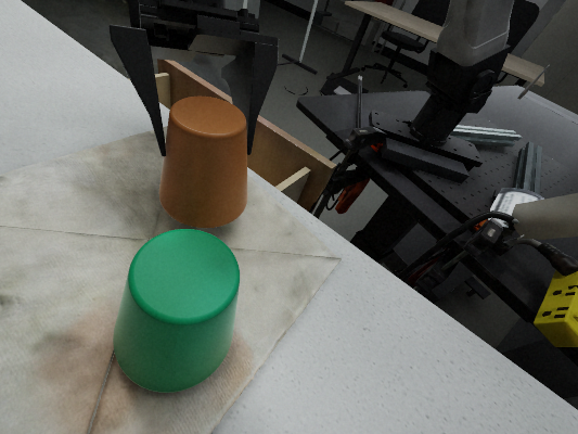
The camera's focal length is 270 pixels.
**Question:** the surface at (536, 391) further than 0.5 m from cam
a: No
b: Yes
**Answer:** a

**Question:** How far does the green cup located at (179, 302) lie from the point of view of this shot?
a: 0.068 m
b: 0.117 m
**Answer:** b

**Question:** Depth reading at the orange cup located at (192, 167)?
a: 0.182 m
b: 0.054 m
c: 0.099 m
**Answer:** a

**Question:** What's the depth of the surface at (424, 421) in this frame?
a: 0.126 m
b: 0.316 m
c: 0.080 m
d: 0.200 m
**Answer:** d

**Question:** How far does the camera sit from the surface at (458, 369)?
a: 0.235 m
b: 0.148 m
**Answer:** a

